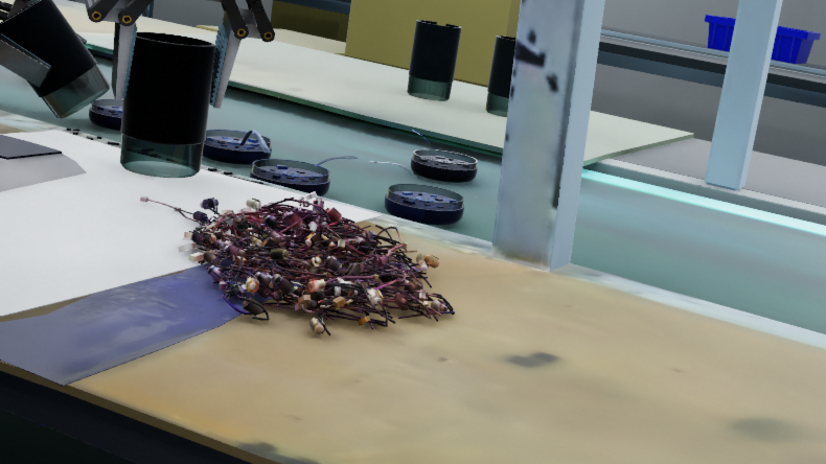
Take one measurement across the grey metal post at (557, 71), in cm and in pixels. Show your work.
Physical size ≈ 5.7 cm
Edge pixels: (513, 66), (594, 76)
Size in the image = √((594 - 513)² + (76 - 66)²) = 82 px
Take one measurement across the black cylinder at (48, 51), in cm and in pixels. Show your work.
Physical size ≈ 10.1 cm
Edge pixels: (21, 10), (85, 106)
Size in the image = √((85 - 21)² + (106 - 10)²) = 115 px
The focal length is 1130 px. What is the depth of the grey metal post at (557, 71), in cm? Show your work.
Depth = focal length × physical size / size in the image = 1130 × 5.7 / 82 = 78.5 cm
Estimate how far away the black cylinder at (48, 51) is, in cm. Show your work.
Depth = focal length × physical size / size in the image = 1130 × 10.1 / 115 = 99.2 cm
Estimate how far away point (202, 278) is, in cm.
63.0
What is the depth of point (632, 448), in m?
0.495
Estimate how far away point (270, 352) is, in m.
0.538
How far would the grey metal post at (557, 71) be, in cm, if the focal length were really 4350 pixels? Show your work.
Depth = focal length × physical size / size in the image = 4350 × 5.7 / 82 = 302.4 cm
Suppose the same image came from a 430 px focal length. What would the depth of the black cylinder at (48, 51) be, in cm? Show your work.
Depth = focal length × physical size / size in the image = 430 × 10.1 / 115 = 37.8 cm
